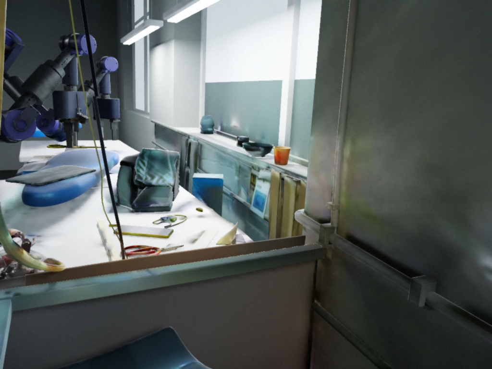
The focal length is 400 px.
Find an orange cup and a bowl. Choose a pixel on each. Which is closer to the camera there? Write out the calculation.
Orange cup: at (281, 151), depth ~ 164.1 cm
Bowl: at (262, 149), depth ~ 181.1 cm
Depths: 164.1 < 181.1
Closer to the camera: orange cup
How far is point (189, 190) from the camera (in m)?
2.633
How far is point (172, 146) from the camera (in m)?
3.240
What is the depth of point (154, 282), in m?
0.786
